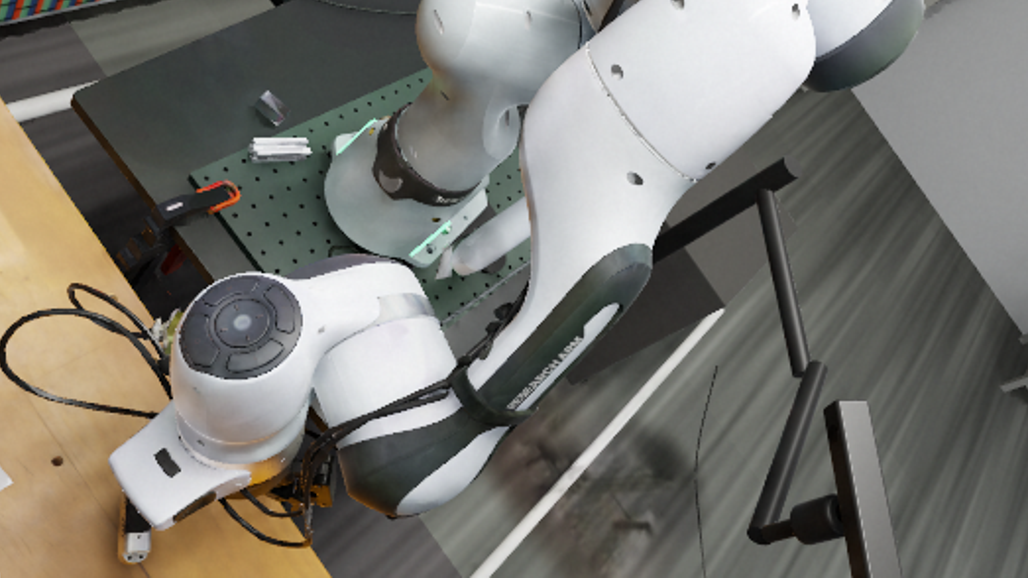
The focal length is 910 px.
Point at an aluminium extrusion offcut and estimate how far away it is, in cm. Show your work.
Location: (276, 152)
Edge pixels: (247, 150), (310, 150)
Size in pixels = 310 - 247 = 63 px
Real size: about 6.9 cm
Distance = focal length * real size / size in pixels = 910 * 6.9 / 63 = 99.7 cm
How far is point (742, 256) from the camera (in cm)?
204.7
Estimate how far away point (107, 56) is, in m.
1.905
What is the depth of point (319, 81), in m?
1.168
